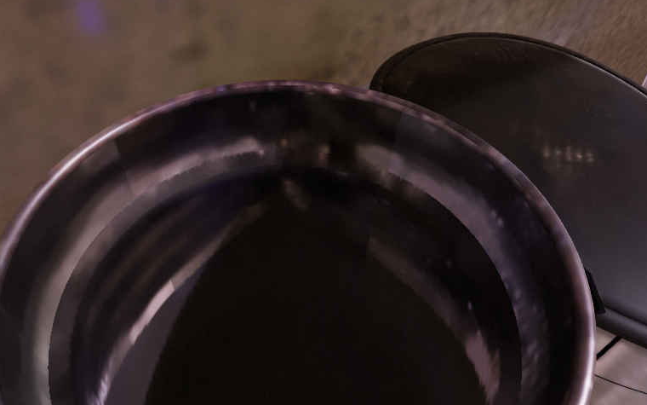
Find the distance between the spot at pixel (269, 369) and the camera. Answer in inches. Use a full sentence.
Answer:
Looking through the camera, the spot at pixel (269, 369) is about 6.6 in away.
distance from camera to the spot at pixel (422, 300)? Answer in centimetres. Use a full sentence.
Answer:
From the lens, the spot at pixel (422, 300) is about 10.3 cm away.
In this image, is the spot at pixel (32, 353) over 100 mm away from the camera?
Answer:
no
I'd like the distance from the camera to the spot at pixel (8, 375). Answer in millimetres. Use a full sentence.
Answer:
Along the camera's viewing axis, the spot at pixel (8, 375) is 49 mm out.
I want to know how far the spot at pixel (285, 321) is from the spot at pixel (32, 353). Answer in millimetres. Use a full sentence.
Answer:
The vector from the spot at pixel (285, 321) to the spot at pixel (32, 353) has a length of 92 mm.
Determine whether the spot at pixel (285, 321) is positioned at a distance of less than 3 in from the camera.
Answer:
no
